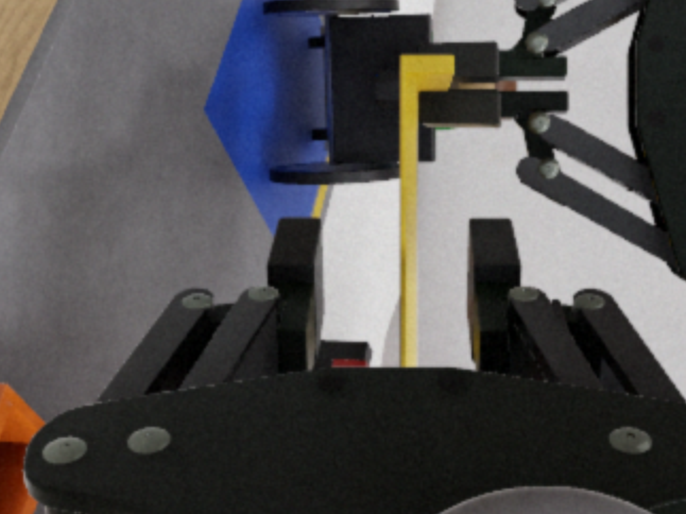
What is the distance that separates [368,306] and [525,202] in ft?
0.400

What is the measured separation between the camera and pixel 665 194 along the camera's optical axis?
26.3 cm

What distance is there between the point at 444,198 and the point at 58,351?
45.5 centimetres

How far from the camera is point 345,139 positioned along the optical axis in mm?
414

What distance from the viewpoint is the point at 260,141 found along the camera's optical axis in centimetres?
42.3

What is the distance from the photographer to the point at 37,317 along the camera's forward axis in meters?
0.302

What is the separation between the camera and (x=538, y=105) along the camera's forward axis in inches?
10.71

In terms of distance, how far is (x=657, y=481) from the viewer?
0.150m

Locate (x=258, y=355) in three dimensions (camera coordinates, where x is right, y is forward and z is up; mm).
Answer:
(-13, 189, -15)

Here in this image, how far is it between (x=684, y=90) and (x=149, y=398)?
5.73 inches

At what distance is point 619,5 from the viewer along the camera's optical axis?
26.5cm

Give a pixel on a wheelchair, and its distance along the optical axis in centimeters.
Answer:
[364, 43], 40.6 centimeters

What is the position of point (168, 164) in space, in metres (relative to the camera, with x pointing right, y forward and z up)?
(-0.050, 0.362, 0.027)

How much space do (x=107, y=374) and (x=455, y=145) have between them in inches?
17.70

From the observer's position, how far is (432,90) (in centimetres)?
27.2
